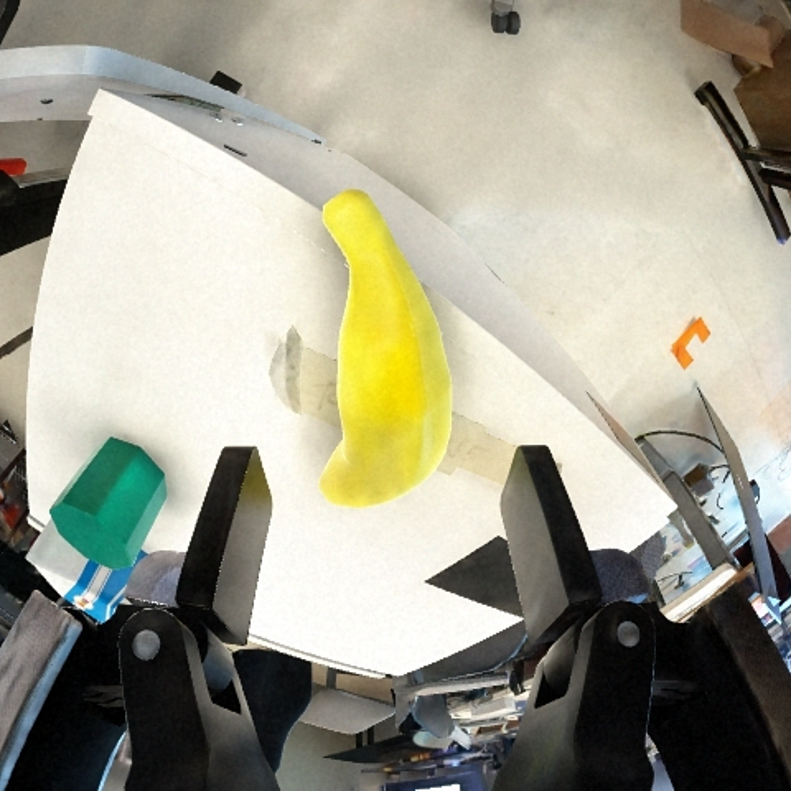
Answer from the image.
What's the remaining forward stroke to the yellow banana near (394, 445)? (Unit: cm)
0.9cm
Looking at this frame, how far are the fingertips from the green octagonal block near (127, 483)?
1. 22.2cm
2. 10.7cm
2
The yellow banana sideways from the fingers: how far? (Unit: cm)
0.2cm to the right
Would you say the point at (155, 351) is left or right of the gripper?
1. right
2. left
2
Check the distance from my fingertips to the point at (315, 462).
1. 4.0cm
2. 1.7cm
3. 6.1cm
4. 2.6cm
3
